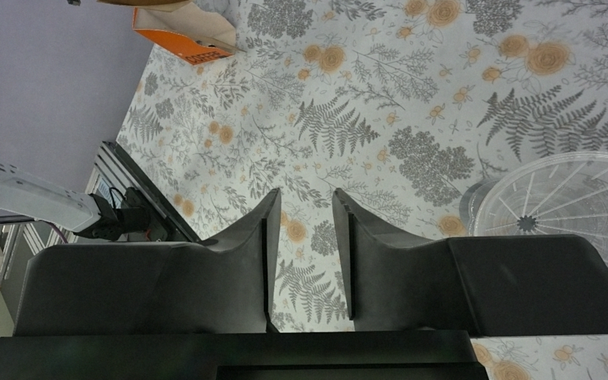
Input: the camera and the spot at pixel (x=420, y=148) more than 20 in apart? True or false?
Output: false
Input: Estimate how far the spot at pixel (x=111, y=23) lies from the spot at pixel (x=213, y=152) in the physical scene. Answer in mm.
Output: ~429 mm
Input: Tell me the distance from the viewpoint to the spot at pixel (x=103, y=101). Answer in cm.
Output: ~69.4 cm
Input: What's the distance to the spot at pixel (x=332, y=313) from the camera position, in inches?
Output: ~17.0 in
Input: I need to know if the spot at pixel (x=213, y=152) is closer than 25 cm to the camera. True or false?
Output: false
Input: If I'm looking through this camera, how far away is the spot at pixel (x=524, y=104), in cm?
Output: ~32.0 cm
